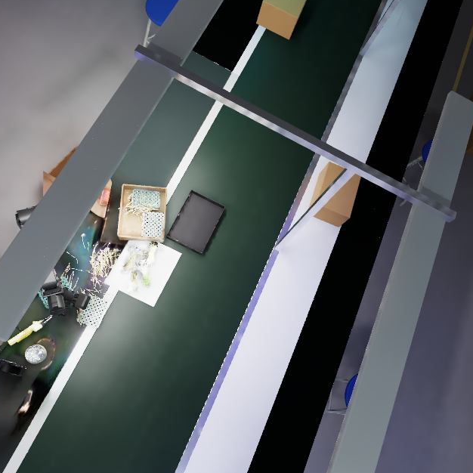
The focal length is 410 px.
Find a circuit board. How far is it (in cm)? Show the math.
Location: (159, 236)
Opposite edges: (151, 237), (152, 212)
Apparent size = √((152 - 151)² + (237 - 212)²) = 25 px
Actual size ≈ 12.6 cm
Distance = focal length × actual size / apparent size = 410 × 12.6 / 25 = 206.6 cm
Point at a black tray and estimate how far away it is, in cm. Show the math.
Location: (193, 215)
Opposite edges: (178, 213), (213, 231)
Apparent size = √((213 - 178)² + (231 - 213)²) = 39 px
Actual size ≈ 19.4 cm
Distance = focal length × actual size / apparent size = 410 × 19.4 / 39 = 203.9 cm
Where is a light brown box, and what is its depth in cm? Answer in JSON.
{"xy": [128, 225], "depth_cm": 196.3}
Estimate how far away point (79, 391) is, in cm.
173.2
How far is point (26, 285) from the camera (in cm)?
103.3
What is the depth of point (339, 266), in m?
2.146
